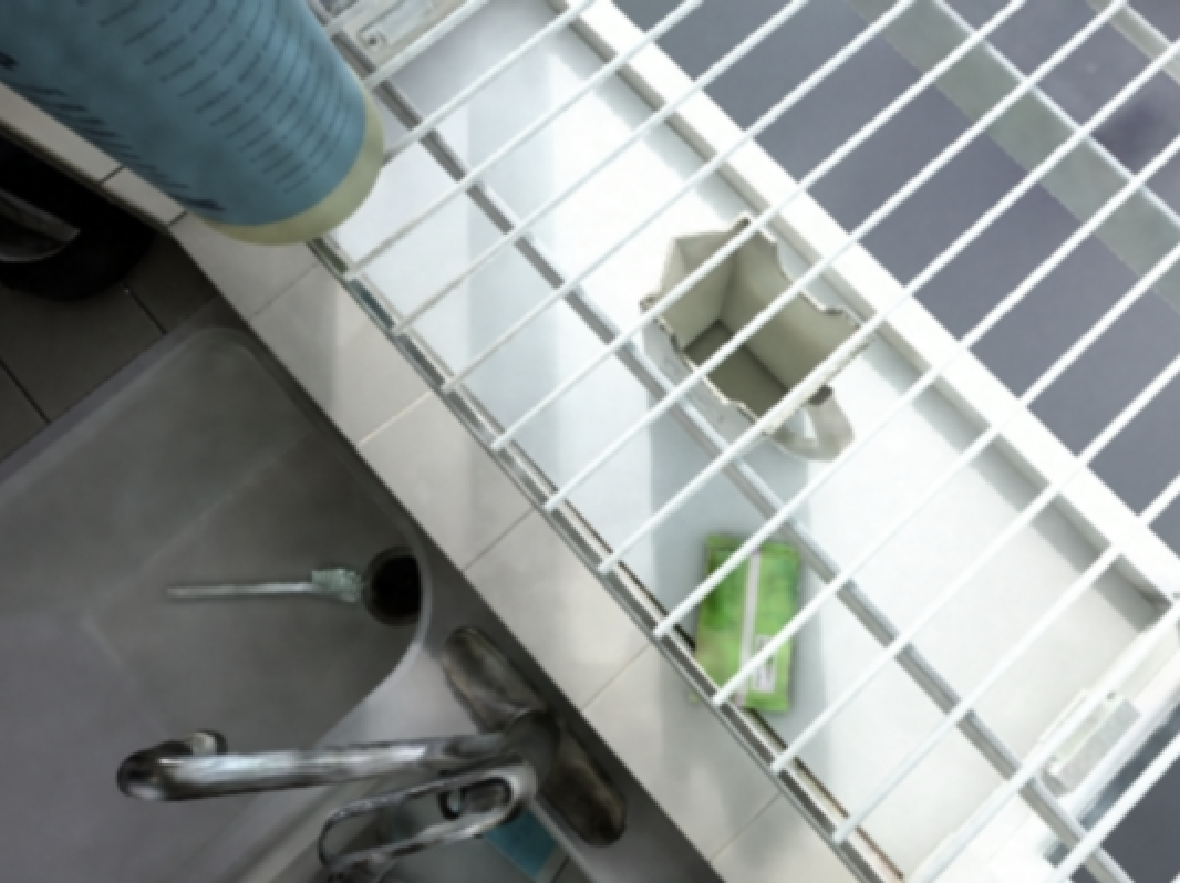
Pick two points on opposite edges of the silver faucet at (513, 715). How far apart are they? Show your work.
Real size ≈ 24.7 cm
Edge pixels: (446, 637), (618, 838)
Size in the image = sqrt((618 - 446)^2 + (838 - 637)^2) = 265 px
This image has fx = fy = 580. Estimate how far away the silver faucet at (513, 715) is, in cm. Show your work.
Distance from the camera = focal length * real size / size in the image = 580 * 24.7 / 265 = 54.1 cm
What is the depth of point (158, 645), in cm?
80.9
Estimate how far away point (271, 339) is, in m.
0.53
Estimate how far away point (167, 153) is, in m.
0.14
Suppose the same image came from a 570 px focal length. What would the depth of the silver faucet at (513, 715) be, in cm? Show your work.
Distance from the camera = focal length * real size / size in the image = 570 * 24.7 / 265 = 53.1 cm
